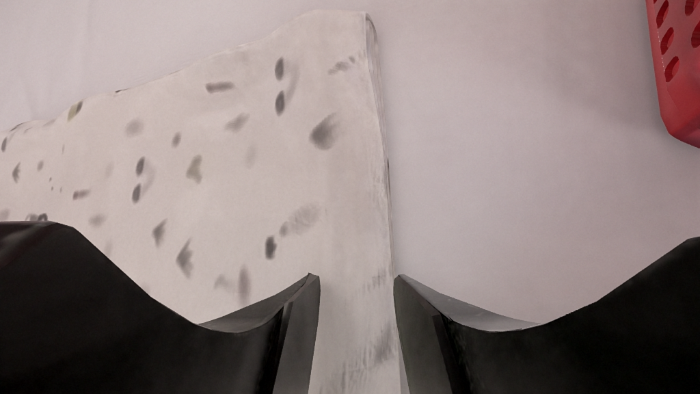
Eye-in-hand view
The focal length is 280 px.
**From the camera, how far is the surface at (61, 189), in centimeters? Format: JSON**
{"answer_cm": 24.9}

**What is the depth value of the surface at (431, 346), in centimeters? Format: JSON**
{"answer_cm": 6.8}

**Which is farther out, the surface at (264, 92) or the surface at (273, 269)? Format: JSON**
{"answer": "surface at (264, 92)"}

